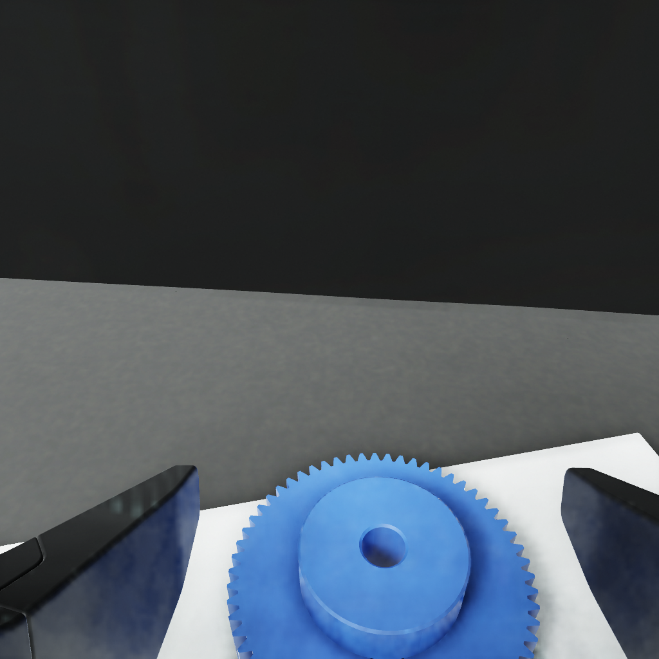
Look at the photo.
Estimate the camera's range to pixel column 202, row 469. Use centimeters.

about 16.0 cm

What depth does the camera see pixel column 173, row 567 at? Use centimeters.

about 9.1 cm

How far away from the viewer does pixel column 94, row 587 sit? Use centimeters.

about 6.7 cm

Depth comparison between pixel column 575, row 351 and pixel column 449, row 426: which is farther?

pixel column 575, row 351

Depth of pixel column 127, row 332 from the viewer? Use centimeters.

about 20.8 cm

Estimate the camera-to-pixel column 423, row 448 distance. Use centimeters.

about 16.5 cm

